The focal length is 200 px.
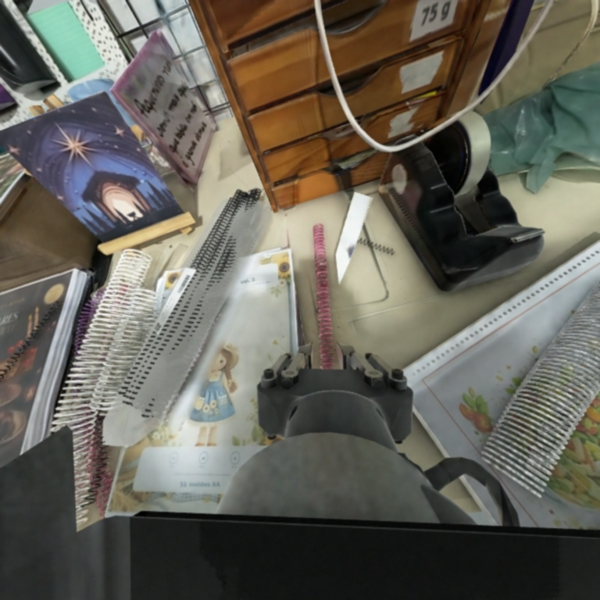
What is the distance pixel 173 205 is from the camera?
330mm

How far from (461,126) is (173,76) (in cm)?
53.3

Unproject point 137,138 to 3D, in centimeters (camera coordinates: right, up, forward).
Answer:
(-22.6, 22.4, 27.5)

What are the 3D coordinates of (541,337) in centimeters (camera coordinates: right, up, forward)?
(23.2, -3.6, 19.0)

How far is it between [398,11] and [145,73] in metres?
0.410

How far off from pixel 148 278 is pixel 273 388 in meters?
0.357

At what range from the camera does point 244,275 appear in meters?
0.289

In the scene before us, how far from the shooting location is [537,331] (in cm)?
19.3

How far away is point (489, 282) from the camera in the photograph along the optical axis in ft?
0.776

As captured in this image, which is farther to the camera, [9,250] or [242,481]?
[9,250]

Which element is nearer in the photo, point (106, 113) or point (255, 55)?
point (255, 55)

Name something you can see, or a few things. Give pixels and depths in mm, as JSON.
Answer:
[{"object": "small wooden easel", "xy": [166, 226], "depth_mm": 341}, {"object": "blue nativity picture tile", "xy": [113, 166], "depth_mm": 284}, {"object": "pink framed quote sign", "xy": [163, 106], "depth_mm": 369}, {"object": "black tape dispenser", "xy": [467, 230], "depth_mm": 237}]

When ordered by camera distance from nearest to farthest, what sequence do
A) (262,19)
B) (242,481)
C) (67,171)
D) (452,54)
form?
1. (242,481)
2. (262,19)
3. (452,54)
4. (67,171)

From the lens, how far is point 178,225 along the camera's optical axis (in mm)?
344

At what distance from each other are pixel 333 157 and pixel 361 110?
58 millimetres

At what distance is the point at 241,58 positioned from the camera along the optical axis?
0.617 ft

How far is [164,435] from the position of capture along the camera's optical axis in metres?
0.223

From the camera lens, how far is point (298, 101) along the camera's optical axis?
226 millimetres
